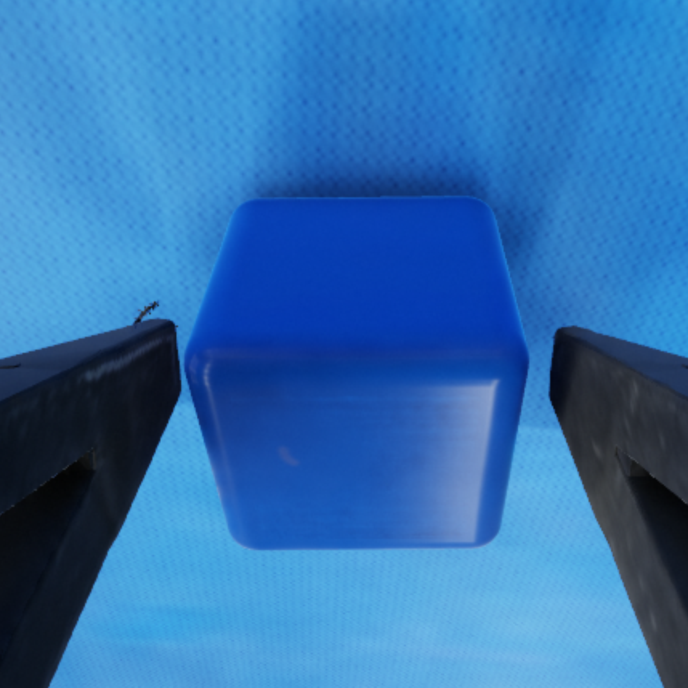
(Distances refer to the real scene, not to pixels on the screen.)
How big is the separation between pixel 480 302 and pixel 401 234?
0.71 inches

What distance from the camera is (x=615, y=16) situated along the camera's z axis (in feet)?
0.281

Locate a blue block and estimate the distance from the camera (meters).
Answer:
(377, 332), 0.077 meters

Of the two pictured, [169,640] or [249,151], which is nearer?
[249,151]

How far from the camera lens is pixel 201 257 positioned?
114mm

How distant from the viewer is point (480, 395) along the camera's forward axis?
7.7 cm

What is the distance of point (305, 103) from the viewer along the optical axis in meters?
0.096

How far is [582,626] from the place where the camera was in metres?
0.192

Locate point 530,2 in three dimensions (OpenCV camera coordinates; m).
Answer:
(0.024, -0.045, 0.085)

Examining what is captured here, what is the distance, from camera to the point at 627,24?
0.086m

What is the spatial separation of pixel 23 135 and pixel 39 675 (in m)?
0.073

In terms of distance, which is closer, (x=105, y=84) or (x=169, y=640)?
(x=105, y=84)

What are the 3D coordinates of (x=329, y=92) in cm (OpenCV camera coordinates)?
(-0.2, -3.6, 9.5)

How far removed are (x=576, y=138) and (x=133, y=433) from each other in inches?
2.98

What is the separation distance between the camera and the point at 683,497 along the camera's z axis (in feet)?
0.217

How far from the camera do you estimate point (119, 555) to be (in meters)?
0.175

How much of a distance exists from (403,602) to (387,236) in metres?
0.128

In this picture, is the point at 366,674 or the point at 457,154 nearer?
the point at 457,154
